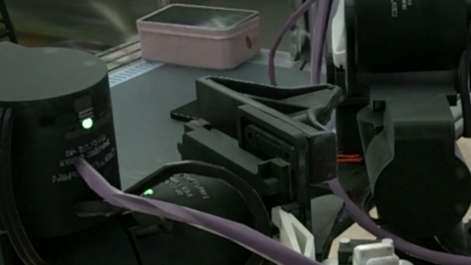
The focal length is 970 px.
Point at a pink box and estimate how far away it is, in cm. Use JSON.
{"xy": [238, 34], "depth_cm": 139.0}
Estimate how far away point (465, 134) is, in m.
0.586
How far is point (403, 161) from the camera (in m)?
0.544
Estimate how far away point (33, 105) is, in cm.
34.2
